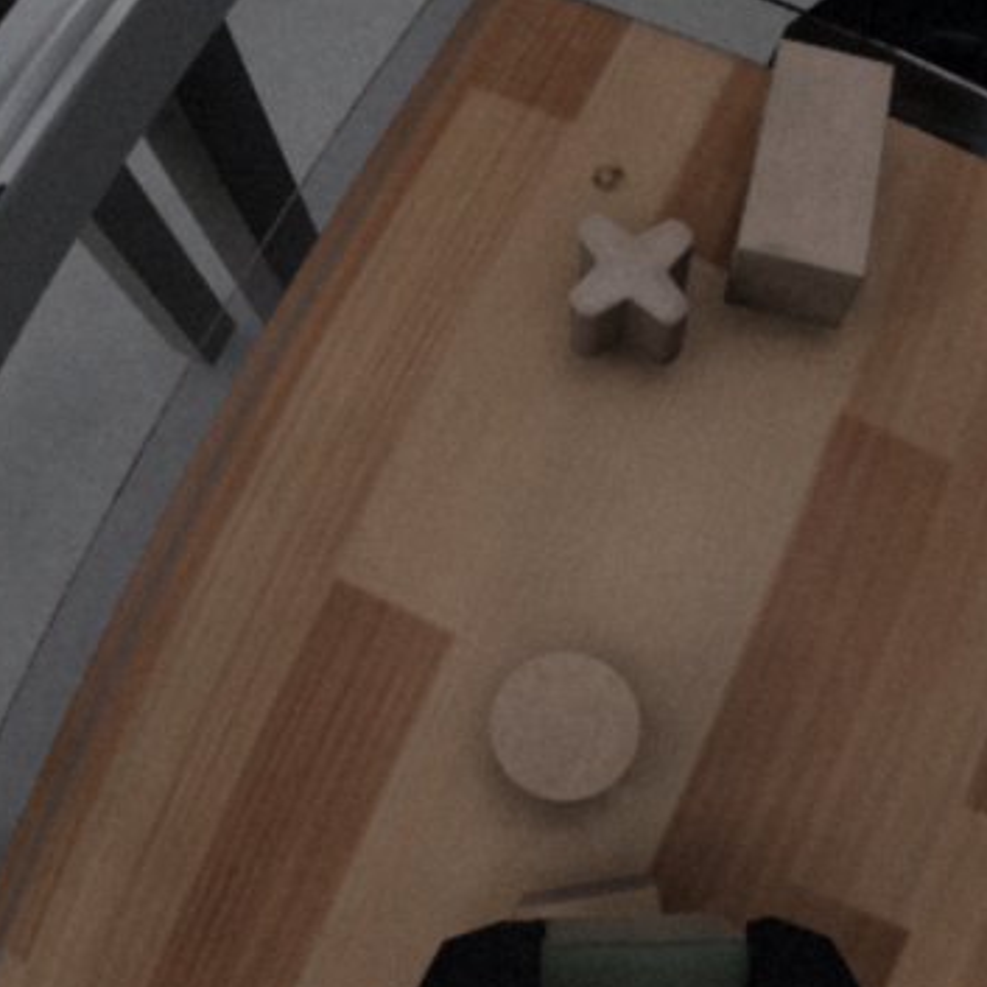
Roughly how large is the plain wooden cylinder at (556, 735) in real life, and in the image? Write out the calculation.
Actual size ~ 2.8 cm
Endpoints: (513, 779), (619, 674)
Size in pixels = sqrt((619 - 513)**2 + (779 - 674)**2) = 149 px
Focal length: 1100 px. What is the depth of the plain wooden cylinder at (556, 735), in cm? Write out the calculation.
Distance = focal length * actual size / size in pixels = 1100 * 2.8 / 149 = 20.7 cm
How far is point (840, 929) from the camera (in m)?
0.221
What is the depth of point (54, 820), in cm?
22.5
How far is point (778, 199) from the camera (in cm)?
22.9
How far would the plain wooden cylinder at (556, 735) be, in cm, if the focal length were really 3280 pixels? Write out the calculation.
Distance = focal length * actual size / size in pixels = 3280 * 2.8 / 149 = 61.6 cm
